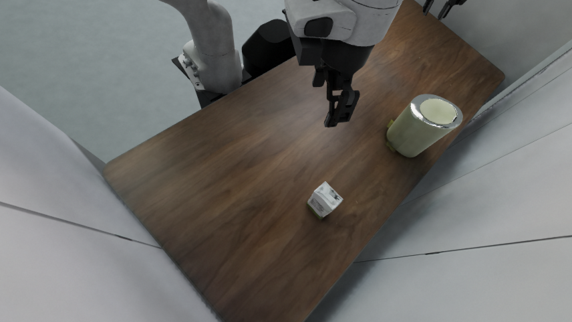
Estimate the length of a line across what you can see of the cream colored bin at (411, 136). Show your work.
Real span: about 13.1 cm
Edges: (408, 103), (435, 141)
Span in the image = sqrt((435 - 408)^2 + (141 - 103)^2) = 47 px
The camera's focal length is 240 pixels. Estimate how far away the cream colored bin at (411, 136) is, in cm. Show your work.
Depth = focal length * real span / span in the image = 240 * 13.1 / 47 = 66.9 cm
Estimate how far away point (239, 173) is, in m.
0.641
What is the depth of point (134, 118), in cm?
141.3
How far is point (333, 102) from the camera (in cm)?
38.3
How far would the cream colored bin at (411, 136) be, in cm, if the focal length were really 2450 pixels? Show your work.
Depth = focal length * real span / span in the image = 2450 * 13.1 / 47 = 682.9 cm
